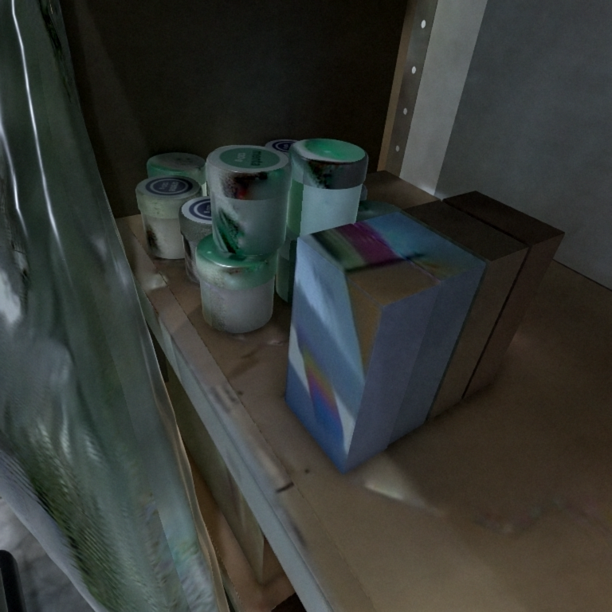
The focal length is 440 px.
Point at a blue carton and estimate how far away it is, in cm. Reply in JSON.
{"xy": [368, 319], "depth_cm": 18.1}
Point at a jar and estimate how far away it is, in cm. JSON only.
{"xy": [237, 170], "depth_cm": 26.7}
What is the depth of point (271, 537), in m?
0.239
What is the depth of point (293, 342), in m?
0.246
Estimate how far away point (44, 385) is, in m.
0.291
